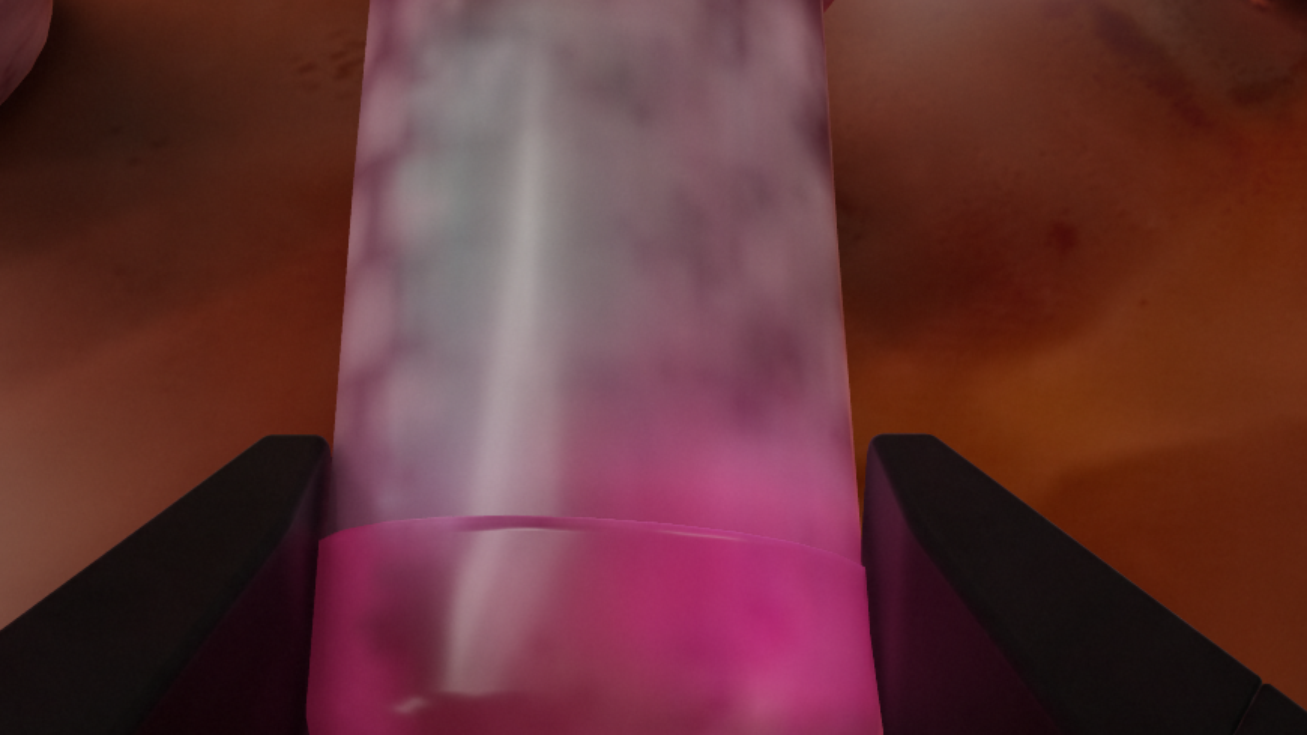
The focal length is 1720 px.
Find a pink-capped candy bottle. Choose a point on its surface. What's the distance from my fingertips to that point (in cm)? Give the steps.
Where the fingertips would meet: at (584, 508), depth ≈ 11.3 cm
Pink-capped candy bottle: at (621, 191), depth ≈ 11.2 cm
Ahead = object depth − fingertip depth = 11.2 − 11.3 = -0.1 cm
Right of the fingertips ≈ 0.2 cm
Down from the fingertips ≈ -2.1 cm
Straight-line distance = √(ahead² + right² + down²) = √((-0.1)² + 0.2² + (-2.1)²) = 2.1 cm
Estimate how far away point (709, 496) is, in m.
0.105
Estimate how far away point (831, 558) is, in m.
0.108
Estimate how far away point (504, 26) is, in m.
0.117
